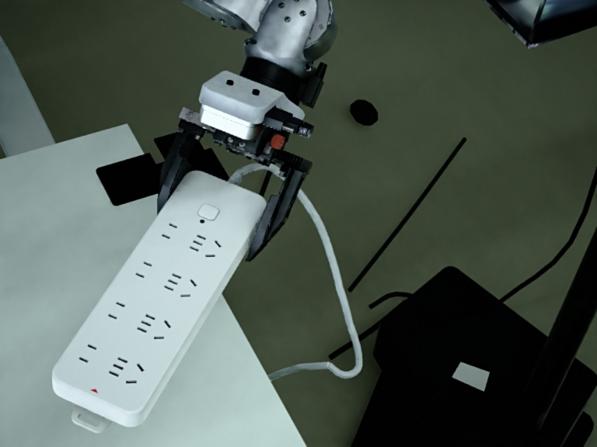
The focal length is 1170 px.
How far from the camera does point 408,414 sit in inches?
64.99

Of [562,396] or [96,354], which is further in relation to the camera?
[562,396]

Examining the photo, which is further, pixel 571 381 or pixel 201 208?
pixel 571 381

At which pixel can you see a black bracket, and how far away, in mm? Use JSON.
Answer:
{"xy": [126, 174], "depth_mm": 1042}

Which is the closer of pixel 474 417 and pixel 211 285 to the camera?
pixel 211 285

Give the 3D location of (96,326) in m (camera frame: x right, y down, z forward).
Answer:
(-0.138, 0.071, 0.804)

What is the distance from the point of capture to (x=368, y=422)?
1643 millimetres

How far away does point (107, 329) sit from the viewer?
0.803 metres

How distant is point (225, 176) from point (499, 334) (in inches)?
28.03

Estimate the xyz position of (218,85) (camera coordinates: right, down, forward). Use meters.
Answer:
(-0.055, -0.096, 0.814)

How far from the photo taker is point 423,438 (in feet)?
5.335

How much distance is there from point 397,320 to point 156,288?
2.860 ft

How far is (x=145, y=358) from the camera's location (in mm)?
793

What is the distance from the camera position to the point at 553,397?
1.498 metres

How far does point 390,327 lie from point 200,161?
642 millimetres

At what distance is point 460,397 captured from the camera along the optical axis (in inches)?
62.52

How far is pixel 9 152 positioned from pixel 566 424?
32.89 inches

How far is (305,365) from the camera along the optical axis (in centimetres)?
102.8

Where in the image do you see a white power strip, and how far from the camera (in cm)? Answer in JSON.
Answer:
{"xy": [163, 303], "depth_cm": 82.2}

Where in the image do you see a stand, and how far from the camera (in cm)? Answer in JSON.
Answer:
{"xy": [520, 396], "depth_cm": 159.8}
